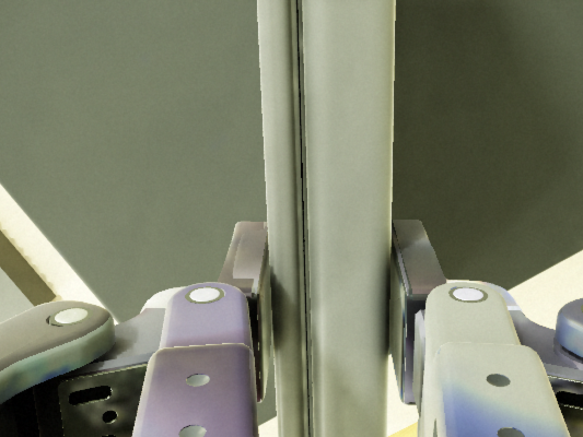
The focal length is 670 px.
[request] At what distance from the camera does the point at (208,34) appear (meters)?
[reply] approx. 0.360 metres
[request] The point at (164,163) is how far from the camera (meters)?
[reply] approx. 0.388 metres
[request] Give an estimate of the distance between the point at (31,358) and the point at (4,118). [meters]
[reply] approx. 0.343 metres
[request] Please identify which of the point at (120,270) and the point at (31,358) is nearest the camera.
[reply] the point at (31,358)
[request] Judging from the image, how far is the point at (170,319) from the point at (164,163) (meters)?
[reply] approx. 0.304 metres
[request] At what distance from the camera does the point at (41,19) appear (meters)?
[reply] approx. 0.370 metres
